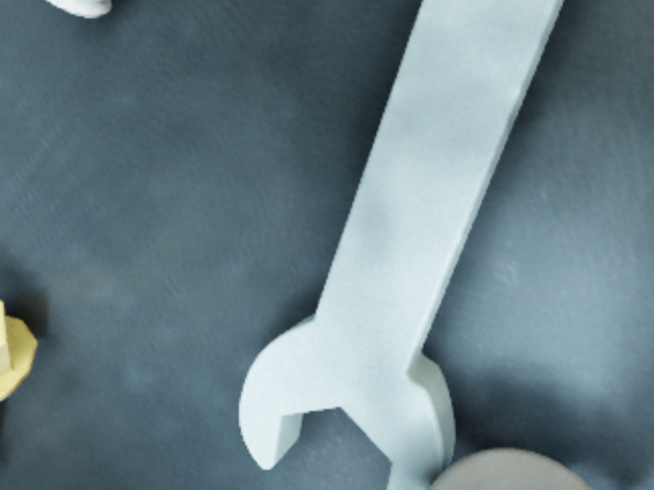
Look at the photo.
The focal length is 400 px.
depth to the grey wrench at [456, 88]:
2.3 in
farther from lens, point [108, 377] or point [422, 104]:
Point [108, 377]
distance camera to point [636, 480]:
2.6 in
